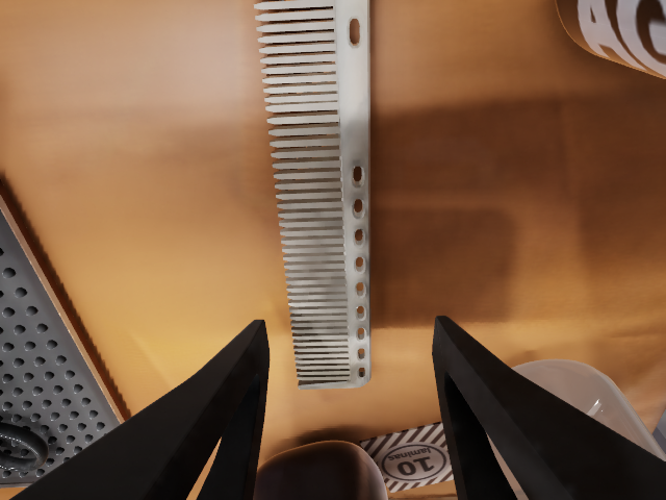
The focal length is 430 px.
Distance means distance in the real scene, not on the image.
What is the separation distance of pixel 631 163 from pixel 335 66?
8.8cm

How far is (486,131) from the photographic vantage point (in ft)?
0.38

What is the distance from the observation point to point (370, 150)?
0.12m

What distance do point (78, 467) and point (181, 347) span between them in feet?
0.35

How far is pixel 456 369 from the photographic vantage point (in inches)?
3.75

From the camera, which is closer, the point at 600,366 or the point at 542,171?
the point at 542,171

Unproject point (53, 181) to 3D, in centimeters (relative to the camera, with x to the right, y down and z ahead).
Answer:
(-8.1, -2.0, 12.5)

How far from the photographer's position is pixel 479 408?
0.268 feet

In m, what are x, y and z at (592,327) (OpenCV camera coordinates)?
(0.094, 0.028, 0.157)

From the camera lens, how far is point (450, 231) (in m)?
0.13

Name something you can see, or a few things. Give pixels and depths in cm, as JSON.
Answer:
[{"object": "white comb", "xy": [335, 295], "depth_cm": 14.3}, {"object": "dark grey scissors", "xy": [32, 439], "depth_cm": 17.6}]

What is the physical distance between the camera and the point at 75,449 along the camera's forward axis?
0.620 ft

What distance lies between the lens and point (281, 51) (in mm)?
102

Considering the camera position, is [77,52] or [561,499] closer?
[561,499]

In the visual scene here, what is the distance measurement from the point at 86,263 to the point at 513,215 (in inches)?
5.37

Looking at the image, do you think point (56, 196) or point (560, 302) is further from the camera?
point (560, 302)

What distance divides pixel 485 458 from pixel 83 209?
0.421 feet

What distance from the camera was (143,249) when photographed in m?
0.14
